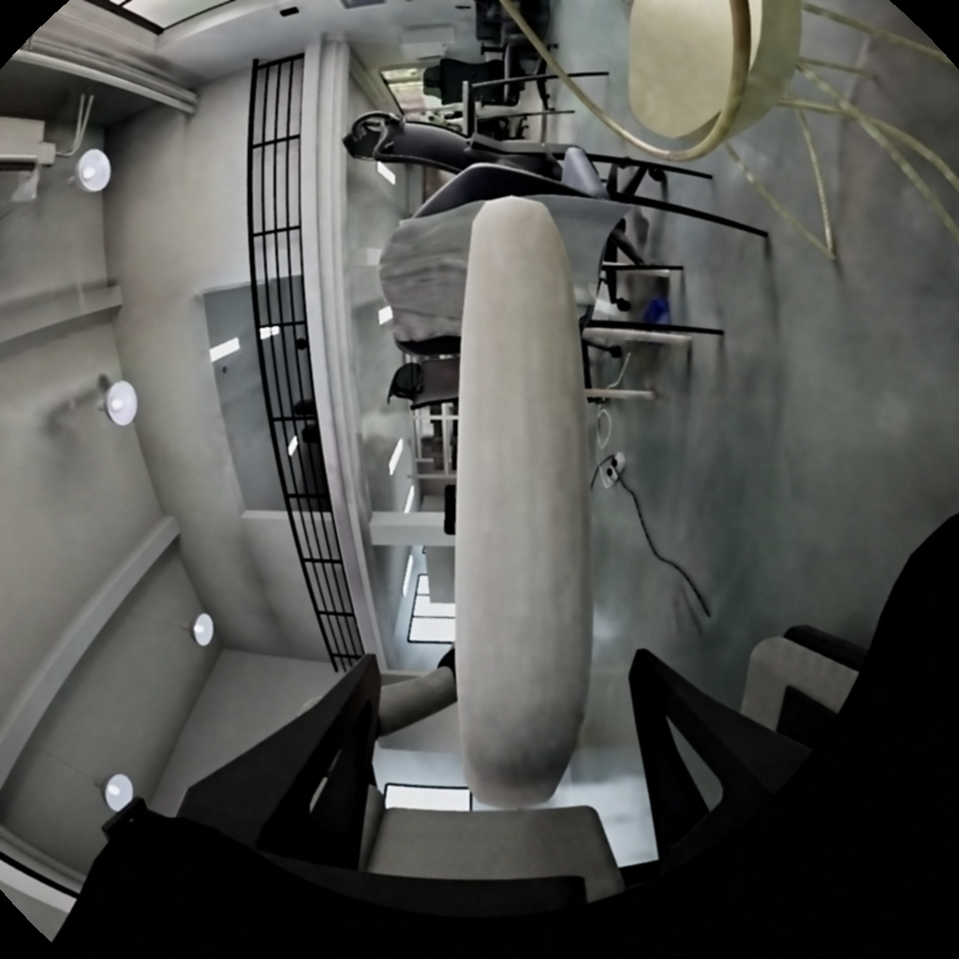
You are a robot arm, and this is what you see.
Align with the spot at <406, 863>: left or right? Reply in plain English. -> With the gripper as reference, the spot at <406, 863> sits to the left.
Ignoring left-right and up-down, how far ahead of the fingers along the gripper's axis is the spot at <471, 850>? Reply in plain English. -> Along the tool axis, the spot at <471, 850> sits beyond the tool tip by 2.8 inches.
Gripper-to-spot at <497, 444> alignment offset, please. Reply in plain English. -> The gripper is lined up with the spot at <497, 444> once it moves 0.2 inches to the left and 2.7 inches up.
How far do I need to slide sideways to line up with the spot at <471, 850>? Reply in plain English. -> Laterally, the spot at <471, 850> lies away from the gripper tips by 0.7 inches to the left.
